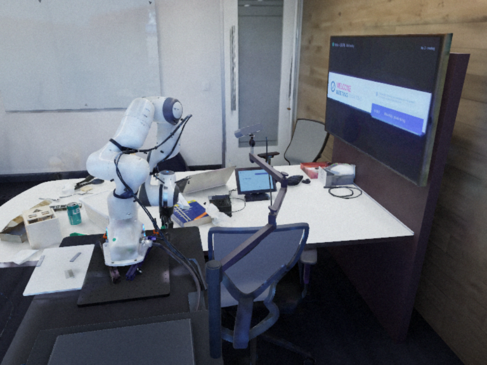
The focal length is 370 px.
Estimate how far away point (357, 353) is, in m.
2.165
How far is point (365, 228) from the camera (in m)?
2.044
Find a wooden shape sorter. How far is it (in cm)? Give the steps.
Pixel: (45, 236)
Endpoints: (26, 231), (59, 223)
Size in pixels = √((59 − 26)² + (231 − 223)²) = 34 px
True size ≈ 15.9 cm
Depth = focal length × true size ÷ size in pixels = 370 × 15.9 ÷ 34 = 173.0 cm
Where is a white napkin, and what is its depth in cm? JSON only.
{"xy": [25, 257], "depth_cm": 171.8}
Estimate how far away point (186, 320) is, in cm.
101.8
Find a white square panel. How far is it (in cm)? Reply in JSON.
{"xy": [68, 271], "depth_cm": 138.1}
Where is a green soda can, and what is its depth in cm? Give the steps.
Pixel: (72, 210)
Endpoints: (71, 202), (76, 225)
Size in pixels = √((76 − 71)² + (225 − 202)²) = 24 px
True size ≈ 13.2 cm
Depth = focal length × true size ÷ size in pixels = 370 × 13.2 ÷ 24 = 203.5 cm
